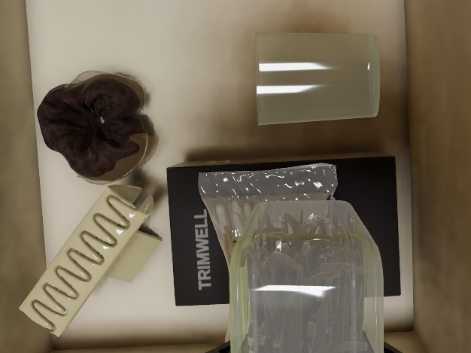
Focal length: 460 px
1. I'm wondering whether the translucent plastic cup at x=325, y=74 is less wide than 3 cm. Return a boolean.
false
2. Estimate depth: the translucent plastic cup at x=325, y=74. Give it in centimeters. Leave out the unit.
25.9
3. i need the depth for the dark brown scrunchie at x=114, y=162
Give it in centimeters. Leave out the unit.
25.9
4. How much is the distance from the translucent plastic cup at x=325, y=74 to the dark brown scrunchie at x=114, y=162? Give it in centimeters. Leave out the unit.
13.0
